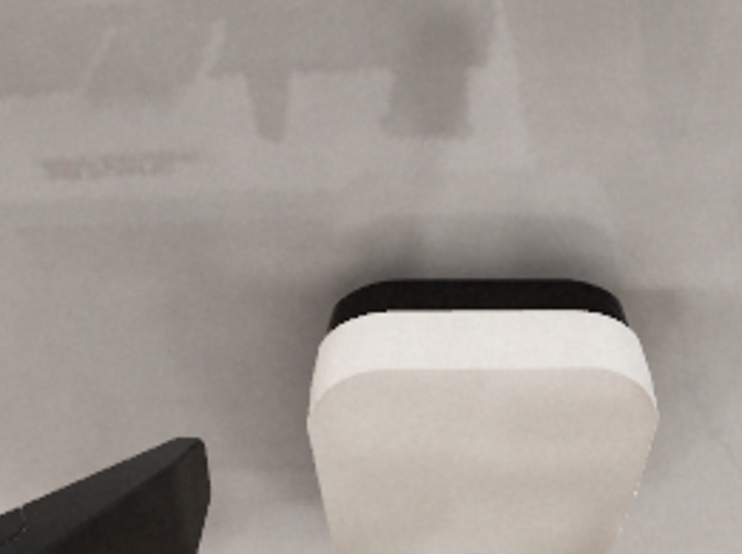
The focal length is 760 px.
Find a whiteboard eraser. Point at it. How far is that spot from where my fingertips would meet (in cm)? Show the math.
Where the fingertips would meet: pixel (494, 476), depth: about 11.1 cm
Whiteboard eraser: pixel (476, 382), depth: about 11.9 cm
Forward = object depth - fingertip depth = 11.9 - 11.1 = 0.8 cm
Right of the fingertips: about -0.2 cm
Down from the fingertips: about -1.4 cm
Total distance = sqrt(forward^2 + right^2 + down^2) = sqrt(0.8^2 + (-0.2)^2 + (-1.4)^2) = 1.6 cm
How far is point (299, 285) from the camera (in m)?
0.139
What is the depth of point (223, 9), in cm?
9.5
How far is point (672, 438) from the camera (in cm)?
18.3
